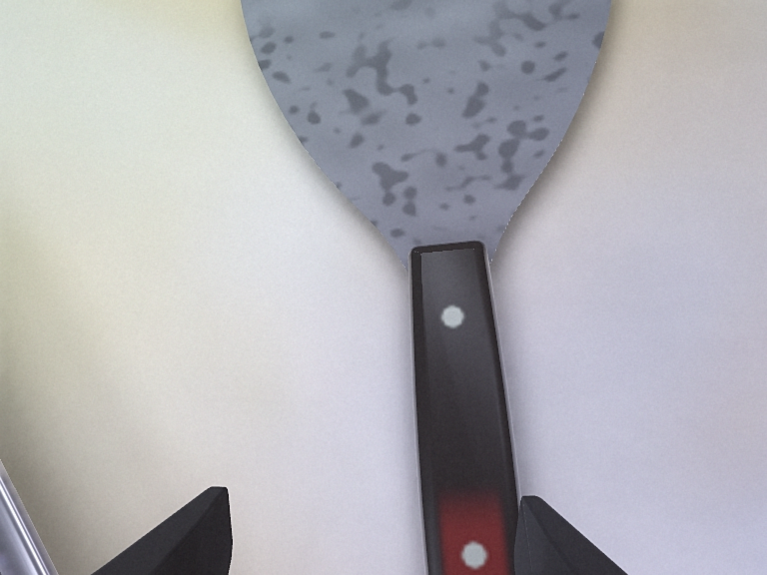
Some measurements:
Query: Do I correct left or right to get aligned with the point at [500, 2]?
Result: right
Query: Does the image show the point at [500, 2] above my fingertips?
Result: yes
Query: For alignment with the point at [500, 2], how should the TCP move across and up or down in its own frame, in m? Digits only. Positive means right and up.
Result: (0.036, 0.084)
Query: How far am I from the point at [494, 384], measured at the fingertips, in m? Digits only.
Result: 0.066
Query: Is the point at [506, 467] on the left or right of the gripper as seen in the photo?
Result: right
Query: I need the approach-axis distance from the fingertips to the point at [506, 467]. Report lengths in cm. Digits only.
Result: 4.7
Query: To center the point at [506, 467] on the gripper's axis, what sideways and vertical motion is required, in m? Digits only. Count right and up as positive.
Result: (0.032, -0.025)
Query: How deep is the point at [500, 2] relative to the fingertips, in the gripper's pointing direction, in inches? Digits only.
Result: 5.3
